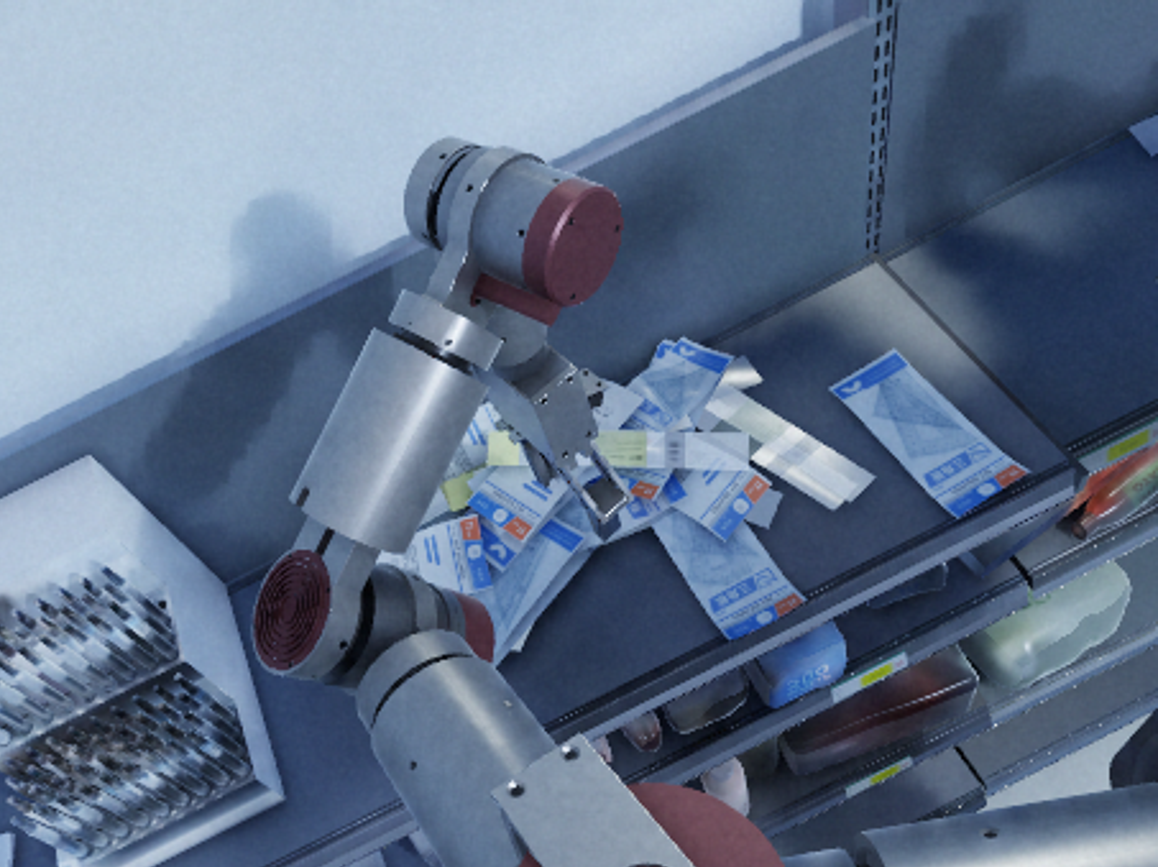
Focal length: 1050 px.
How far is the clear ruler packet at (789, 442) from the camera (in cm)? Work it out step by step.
Physical span ~ 17.0 cm
Edge pixels: (718, 398), (863, 489)
Apparent span = sqrt((863 - 718)**2 + (489 - 398)**2) = 171 px
Distance = focal length * physical span / apparent span = 1050 * 17.0 / 171 = 104.4 cm
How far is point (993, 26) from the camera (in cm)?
93.3
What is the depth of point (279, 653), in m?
0.581
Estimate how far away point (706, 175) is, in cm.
92.9
